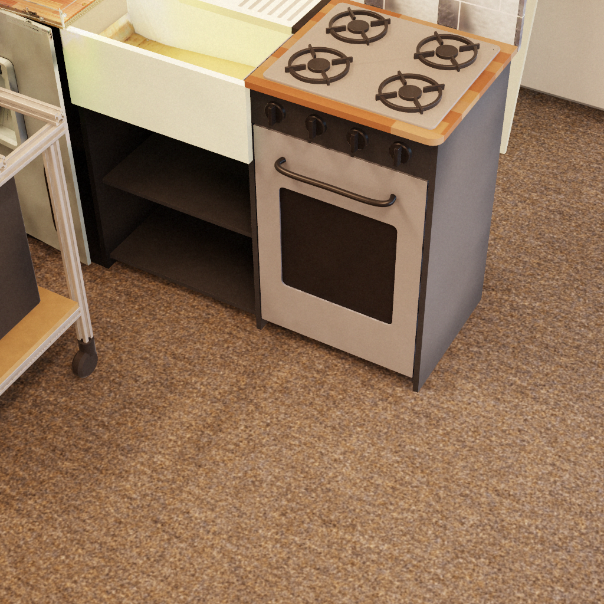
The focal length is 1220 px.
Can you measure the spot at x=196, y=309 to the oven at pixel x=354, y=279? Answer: ~0.4 metres
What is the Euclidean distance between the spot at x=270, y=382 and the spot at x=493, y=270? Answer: ~0.5 metres
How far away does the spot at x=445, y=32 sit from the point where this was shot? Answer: ~1.9 metres
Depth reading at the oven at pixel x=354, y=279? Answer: ~1.9 metres
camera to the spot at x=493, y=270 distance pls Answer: ~2.3 metres
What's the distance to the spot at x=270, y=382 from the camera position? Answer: ~2.1 metres
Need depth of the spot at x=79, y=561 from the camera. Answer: ~1.8 metres
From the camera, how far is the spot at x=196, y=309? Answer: ~2.2 metres
